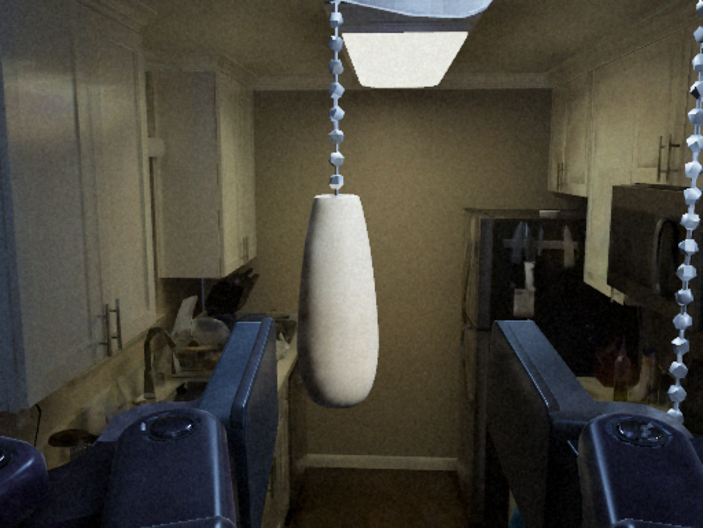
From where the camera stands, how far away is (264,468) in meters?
0.099

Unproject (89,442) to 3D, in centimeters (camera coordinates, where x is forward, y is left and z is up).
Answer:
(189.4, 75.4, -51.2)

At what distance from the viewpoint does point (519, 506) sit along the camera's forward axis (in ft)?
0.320

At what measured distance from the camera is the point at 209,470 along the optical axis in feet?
0.215

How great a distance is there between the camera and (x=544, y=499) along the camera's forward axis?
85 mm

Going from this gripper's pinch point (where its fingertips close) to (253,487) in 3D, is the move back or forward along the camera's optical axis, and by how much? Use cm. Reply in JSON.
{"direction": "back", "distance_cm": 3.4}

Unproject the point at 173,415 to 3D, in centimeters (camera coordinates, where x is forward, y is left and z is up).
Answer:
(7.5, 2.0, -1.7)

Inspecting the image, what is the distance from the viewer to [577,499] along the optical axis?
76 mm

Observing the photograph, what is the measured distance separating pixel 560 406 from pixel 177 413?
0.048 m

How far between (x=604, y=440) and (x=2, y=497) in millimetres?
62

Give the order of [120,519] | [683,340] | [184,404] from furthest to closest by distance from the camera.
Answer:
[683,340] → [184,404] → [120,519]

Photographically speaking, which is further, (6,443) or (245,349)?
(245,349)

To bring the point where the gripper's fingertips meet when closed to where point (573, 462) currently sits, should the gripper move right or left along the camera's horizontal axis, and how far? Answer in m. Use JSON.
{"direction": "right", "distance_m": 0.020}

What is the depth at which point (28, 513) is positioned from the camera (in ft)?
0.217

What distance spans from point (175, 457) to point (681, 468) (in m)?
0.052

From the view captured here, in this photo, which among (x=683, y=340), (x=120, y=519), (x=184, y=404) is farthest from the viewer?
(x=683, y=340)

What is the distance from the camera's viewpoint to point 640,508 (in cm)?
6.0

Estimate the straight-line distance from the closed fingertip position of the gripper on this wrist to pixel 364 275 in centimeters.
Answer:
1.8

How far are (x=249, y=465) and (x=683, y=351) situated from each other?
0.075m

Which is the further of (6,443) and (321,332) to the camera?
(321,332)

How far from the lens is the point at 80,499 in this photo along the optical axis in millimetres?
70

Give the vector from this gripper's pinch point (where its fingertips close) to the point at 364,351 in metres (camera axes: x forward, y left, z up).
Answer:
(0.004, 0.004, 0.003)

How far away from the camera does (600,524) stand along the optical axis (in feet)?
0.195

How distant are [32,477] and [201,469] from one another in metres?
0.017

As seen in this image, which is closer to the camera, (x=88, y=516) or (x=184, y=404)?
(x=88, y=516)

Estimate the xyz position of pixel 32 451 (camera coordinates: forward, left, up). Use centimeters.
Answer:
(7.0, 3.4, -2.0)
